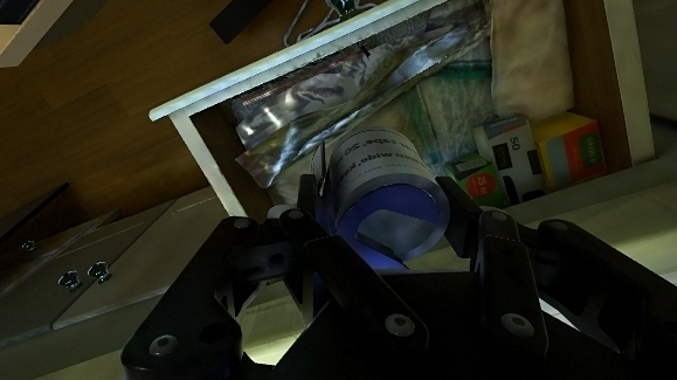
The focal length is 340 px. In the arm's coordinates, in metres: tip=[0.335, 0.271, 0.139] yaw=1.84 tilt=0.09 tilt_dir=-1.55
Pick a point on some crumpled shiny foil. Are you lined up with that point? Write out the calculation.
Crumpled shiny foil: at (280, 146)
Where the gripper would land: (356, 105)
Error right in the picture ≈ -0.087 m
Error up in the picture ≈ -0.048 m
Picture right, in the arm's axes = (cos(yaw), sin(yaw)) = (cos(1.84), sin(1.84)) = (-0.266, 0.964)
Picture up, in the arm's axes = (-sin(yaw), cos(yaw)) = (-0.964, -0.266)
Move = error right · picture right + error up · picture up = -0.087 · (-0.266, 0.964) + (-0.048) · (-0.964, -0.266) = (0.069, -0.071) m
Target = tip + move = (0.335, 0.271) + (0.069, -0.071) = (0.404, 0.200) m
Distance to move = √(0.069² + (-0.071)²) = 0.099 m
Lined up (within 0.02 m)? 0.099 ≥ 0.02, so no
